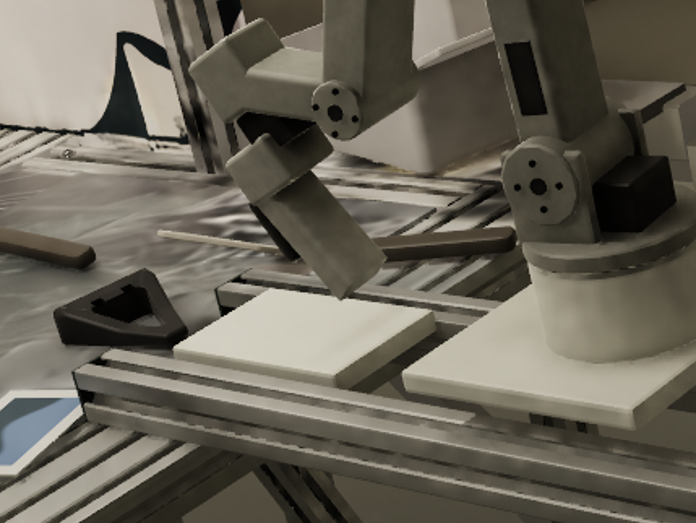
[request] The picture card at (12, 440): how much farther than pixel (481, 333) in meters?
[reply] 0.159 metres
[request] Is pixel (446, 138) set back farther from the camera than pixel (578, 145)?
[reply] yes
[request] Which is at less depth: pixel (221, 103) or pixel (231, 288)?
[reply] pixel (221, 103)
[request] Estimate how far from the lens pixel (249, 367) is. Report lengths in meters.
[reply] 1.137 metres
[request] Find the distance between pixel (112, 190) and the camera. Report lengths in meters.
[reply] 1.566 metres
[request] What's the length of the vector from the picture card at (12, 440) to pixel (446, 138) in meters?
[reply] 0.390 metres
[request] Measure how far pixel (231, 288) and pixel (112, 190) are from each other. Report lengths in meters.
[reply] 0.337 metres
